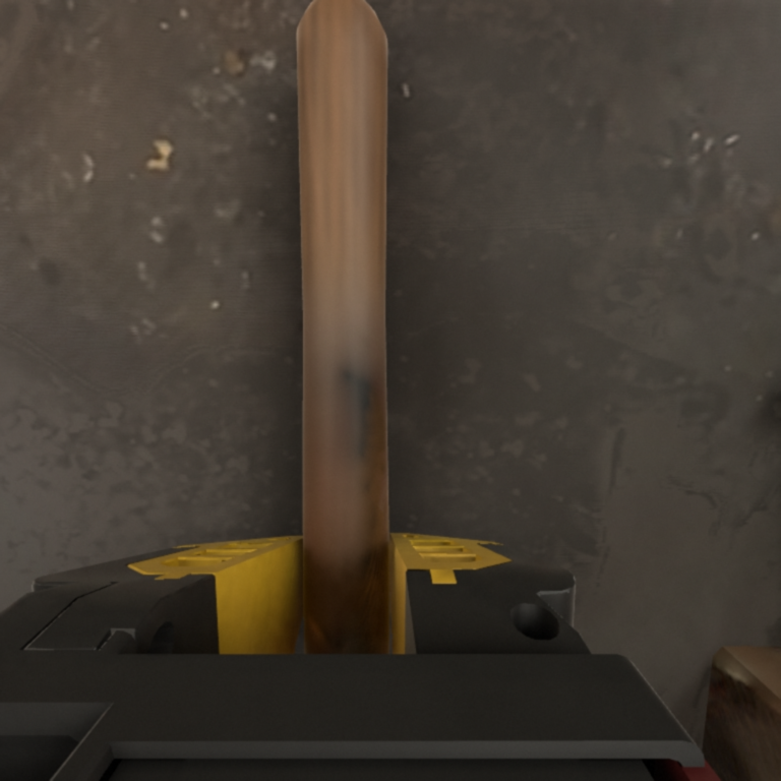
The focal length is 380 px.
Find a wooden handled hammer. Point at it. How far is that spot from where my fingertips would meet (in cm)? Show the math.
Where the fingertips would meet: pixel (351, 558), depth ≈ 11.8 cm
Wooden handled hammer: pixel (342, 116), depth ≈ 8.4 cm
Forward = object depth − fingertip depth = 8.4 − 11.8 = -3.4 cm
Right of the fingertips ≈ 0.1 cm
Down from the fingertips ≈ -11.2 cm
Straight-line distance = √(forward² + right² + down²) = √((-3.4)² + 0.1² + (-11.2)²) = 11.7 cm
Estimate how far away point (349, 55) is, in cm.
8.3
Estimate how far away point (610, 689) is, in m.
0.03
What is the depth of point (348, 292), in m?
0.09
